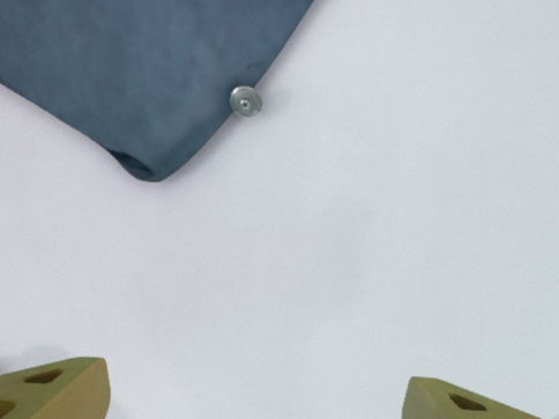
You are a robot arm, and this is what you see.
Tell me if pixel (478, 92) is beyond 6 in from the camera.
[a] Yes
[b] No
a

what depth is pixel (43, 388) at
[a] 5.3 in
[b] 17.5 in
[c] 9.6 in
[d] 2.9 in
d

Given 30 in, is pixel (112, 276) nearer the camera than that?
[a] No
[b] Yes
b

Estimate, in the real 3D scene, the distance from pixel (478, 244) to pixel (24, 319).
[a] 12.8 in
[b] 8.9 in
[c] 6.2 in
a

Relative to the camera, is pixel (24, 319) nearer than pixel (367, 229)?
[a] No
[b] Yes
a

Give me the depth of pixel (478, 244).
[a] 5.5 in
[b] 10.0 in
b

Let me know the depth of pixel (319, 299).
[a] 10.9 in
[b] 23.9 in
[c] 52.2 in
a

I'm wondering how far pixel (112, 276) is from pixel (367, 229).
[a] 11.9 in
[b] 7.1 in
b

